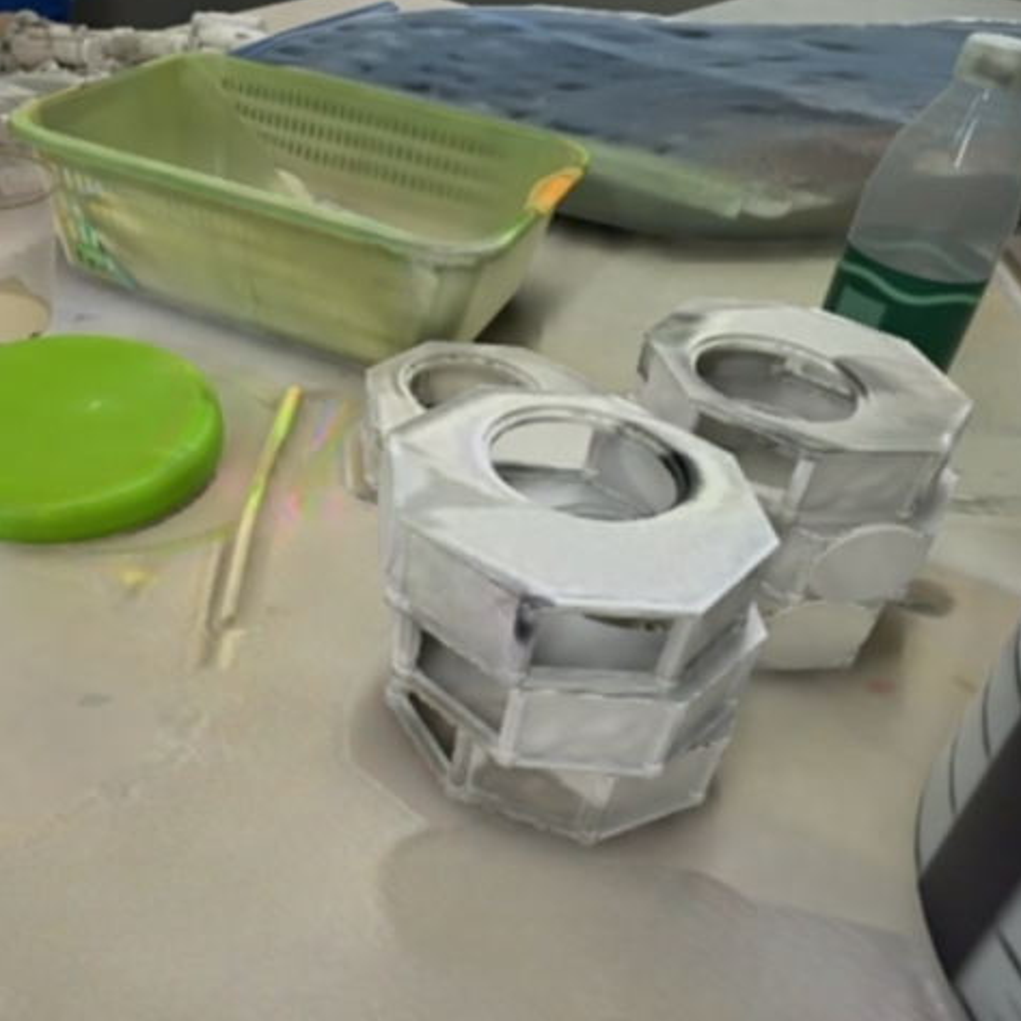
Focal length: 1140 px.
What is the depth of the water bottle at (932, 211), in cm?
48.3
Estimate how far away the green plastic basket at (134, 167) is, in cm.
61.2
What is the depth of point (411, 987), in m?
0.326
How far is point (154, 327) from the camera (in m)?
0.629
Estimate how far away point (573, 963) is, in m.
0.338
